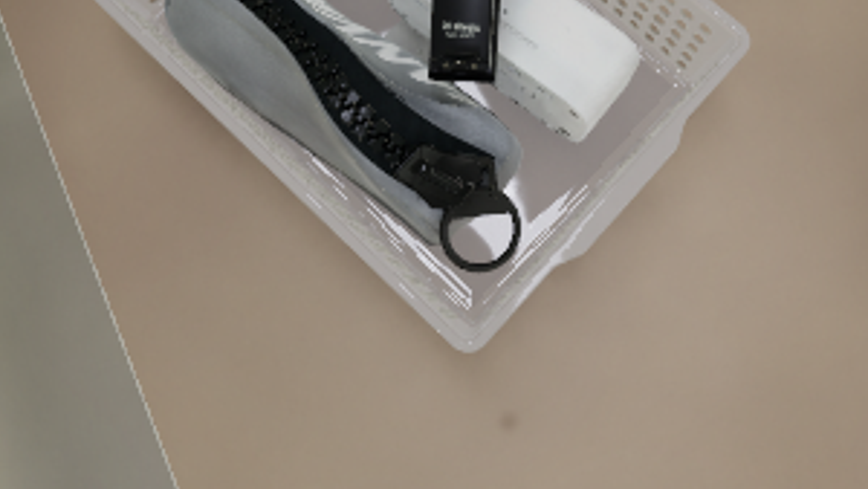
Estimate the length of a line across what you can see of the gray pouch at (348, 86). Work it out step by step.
True span ≈ 7.6 cm
Opposite edges: (302, 147), (385, 38)
Span in pixels = √((385 − 302)² + (147 − 38)²) = 137 px
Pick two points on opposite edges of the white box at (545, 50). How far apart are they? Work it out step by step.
True span ≈ 7.2 cm
Opposite edges: (500, 18), (615, 100)
Span in pixels = √((615 − 500)² + (100 − 18)²) = 141 px
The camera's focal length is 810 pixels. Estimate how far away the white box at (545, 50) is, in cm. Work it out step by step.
Distance = focal length × true span ÷ span in pixels = 810 × 7.2 ÷ 141 = 41.4 cm
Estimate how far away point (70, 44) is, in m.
0.48
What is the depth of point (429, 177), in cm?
36.4
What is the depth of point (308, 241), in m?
0.45
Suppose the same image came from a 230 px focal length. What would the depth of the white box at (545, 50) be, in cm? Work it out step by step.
Distance = focal length × true span ÷ span in pixels = 230 × 7.2 ÷ 141 = 11.7 cm
